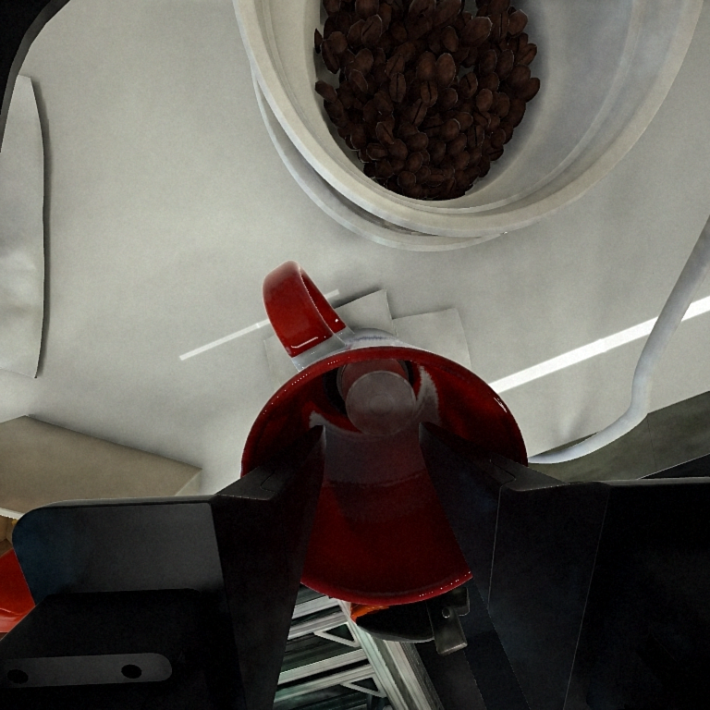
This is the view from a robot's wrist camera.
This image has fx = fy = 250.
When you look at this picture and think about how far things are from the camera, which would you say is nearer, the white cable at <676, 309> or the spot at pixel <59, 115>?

white cable at <676, 309>

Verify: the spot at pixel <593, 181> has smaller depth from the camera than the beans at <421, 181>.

yes

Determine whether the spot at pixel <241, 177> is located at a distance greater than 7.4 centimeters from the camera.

yes

